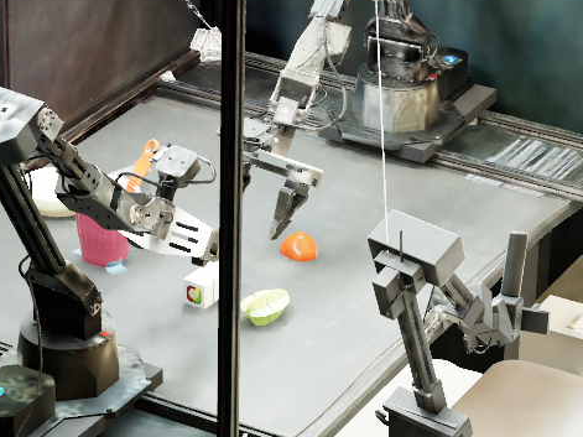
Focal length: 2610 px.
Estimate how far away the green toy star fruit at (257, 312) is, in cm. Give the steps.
Real span ~ 4.5 cm
Endpoints: (248, 296), (264, 324)
Apparent span = sqrt((264 - 248)**2 + (324 - 296)**2) = 32 px
Depth = focal length * real span / apparent span = 2610 * 4.5 / 32 = 367.0 cm
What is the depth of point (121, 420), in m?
3.38
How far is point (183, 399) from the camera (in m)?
3.42
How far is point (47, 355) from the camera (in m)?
3.33
